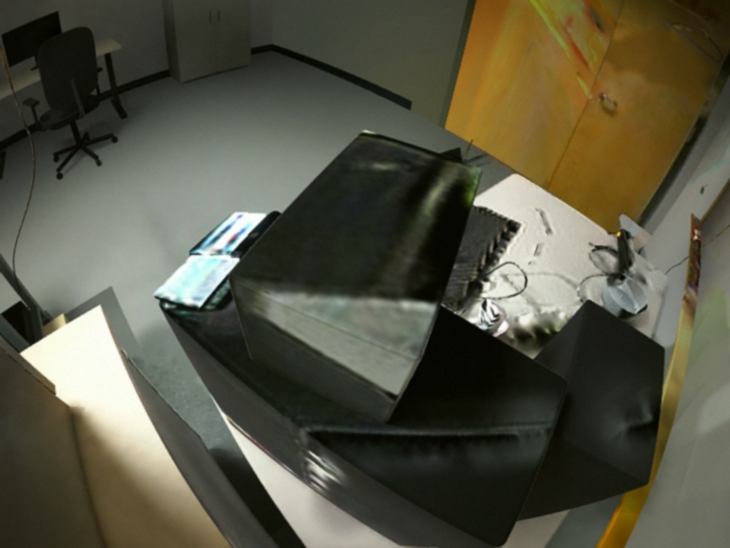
- which of the box at (373, 224) and point (98, 496) does the camera see from farther away
A. point (98, 496)
B. the box at (373, 224)
- A
- Straight-line distance, the box at (373, 224) to point (632, 452)?
A. 39.1 centimeters
B. 19.7 centimeters
- A
- Taking 20 centimeters as the threshold, is point (183, 279) beyond it from the camera?
A. No
B. Yes
- B
